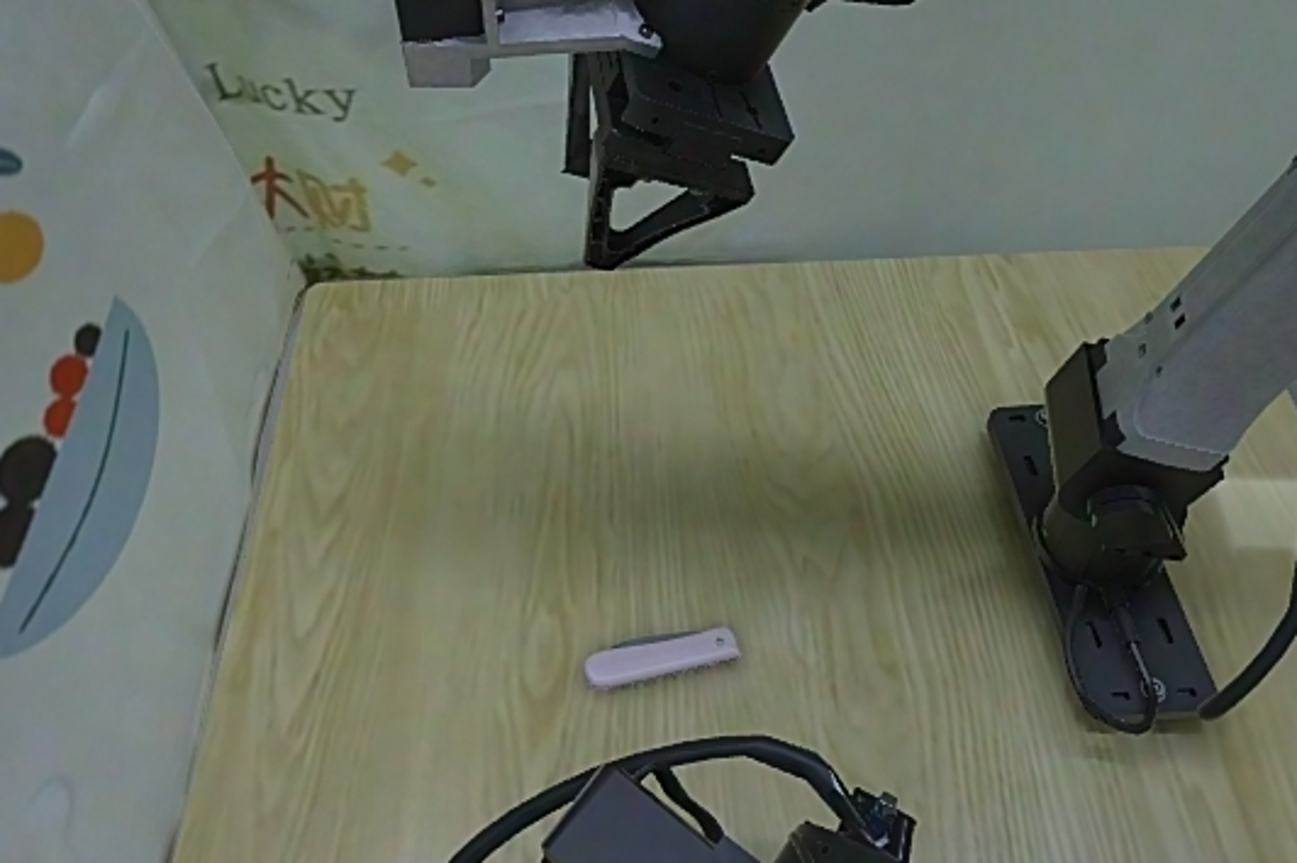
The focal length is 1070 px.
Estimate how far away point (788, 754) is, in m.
0.47
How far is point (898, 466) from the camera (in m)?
0.71
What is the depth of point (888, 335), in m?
0.78
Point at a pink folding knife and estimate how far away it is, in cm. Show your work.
Location: (698, 644)
Edge pixels: (585, 672), (733, 637)
Span in the image = √((733 − 585)² + (672 − 637)²) = 152 px
Actual span ≈ 9.0 cm
Depth = focal length × actual span ÷ span in the image = 1070 × 9.0 ÷ 152 = 63.4 cm
